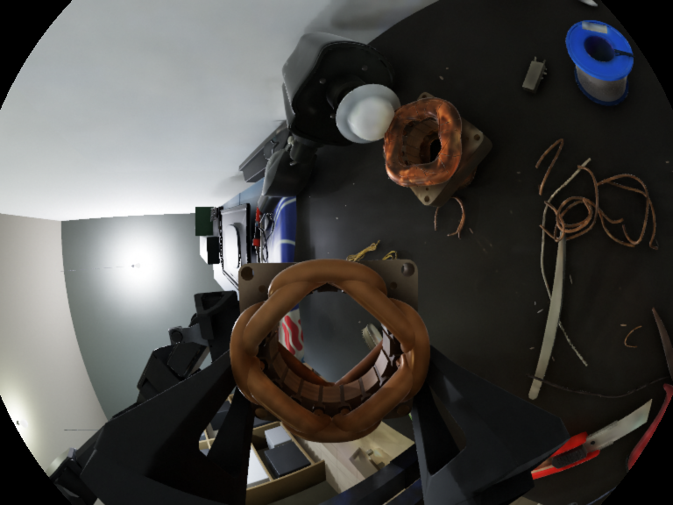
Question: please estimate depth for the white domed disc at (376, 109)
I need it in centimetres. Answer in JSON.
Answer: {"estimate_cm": 18.0}

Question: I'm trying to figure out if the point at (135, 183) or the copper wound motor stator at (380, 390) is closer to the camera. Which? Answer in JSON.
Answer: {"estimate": "copper wound motor stator at (380, 390)"}

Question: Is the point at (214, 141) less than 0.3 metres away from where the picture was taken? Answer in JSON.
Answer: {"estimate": false}

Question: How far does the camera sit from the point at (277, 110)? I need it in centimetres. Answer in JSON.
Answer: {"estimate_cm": 50.9}

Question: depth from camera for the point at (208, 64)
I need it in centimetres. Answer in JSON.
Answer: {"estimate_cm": 29.7}

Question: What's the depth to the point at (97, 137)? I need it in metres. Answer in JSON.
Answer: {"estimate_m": 0.414}

